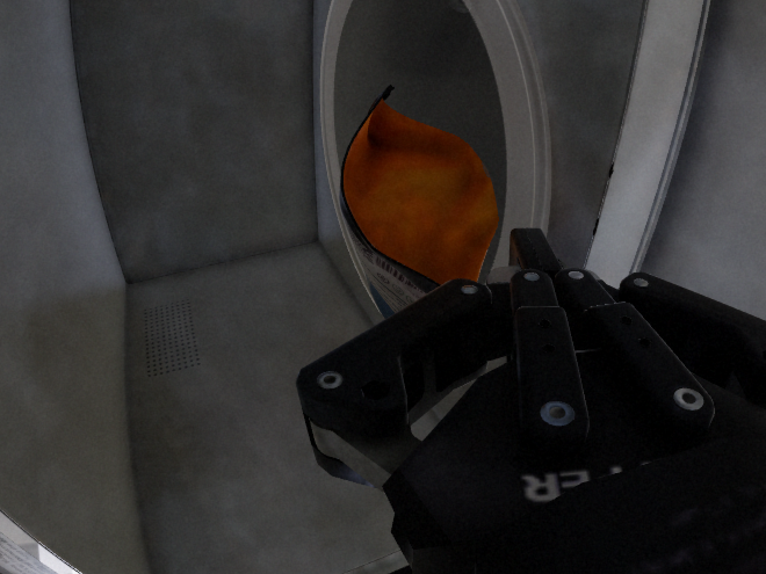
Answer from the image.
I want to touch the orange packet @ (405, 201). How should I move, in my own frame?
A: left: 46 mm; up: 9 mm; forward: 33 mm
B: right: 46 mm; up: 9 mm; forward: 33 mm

A: left: 46 mm; up: 9 mm; forward: 33 mm

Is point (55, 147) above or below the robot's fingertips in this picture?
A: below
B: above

B: above

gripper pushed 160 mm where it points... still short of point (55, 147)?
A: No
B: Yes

A: No

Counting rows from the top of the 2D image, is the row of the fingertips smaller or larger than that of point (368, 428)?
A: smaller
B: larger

A: smaller

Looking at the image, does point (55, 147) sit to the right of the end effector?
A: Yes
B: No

B: No

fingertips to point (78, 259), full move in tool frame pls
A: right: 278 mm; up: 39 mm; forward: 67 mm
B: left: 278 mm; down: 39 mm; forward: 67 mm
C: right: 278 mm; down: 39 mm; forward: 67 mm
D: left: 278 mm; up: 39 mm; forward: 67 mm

B: left: 278 mm; down: 39 mm; forward: 67 mm

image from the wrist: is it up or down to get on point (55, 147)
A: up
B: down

A: up

